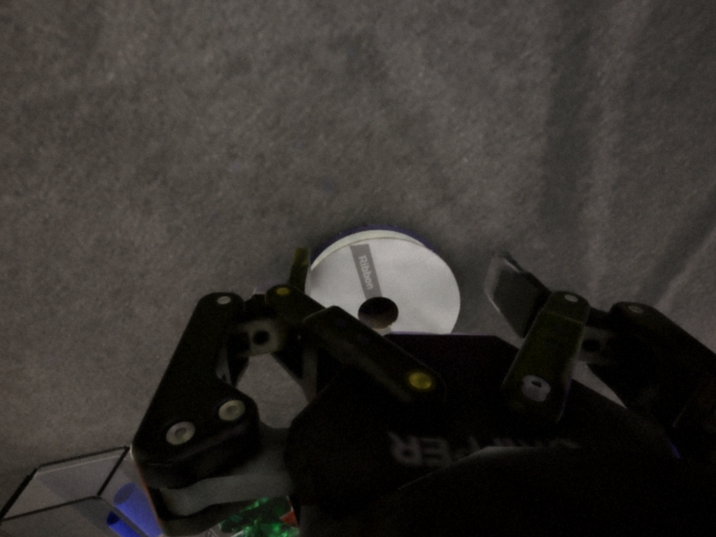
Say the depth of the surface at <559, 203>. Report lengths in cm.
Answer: Around 17.1 centimeters.
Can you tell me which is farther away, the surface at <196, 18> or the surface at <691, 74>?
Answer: The surface at <691, 74> is further away.
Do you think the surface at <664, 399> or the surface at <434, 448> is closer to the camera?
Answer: Should be the surface at <434, 448>.
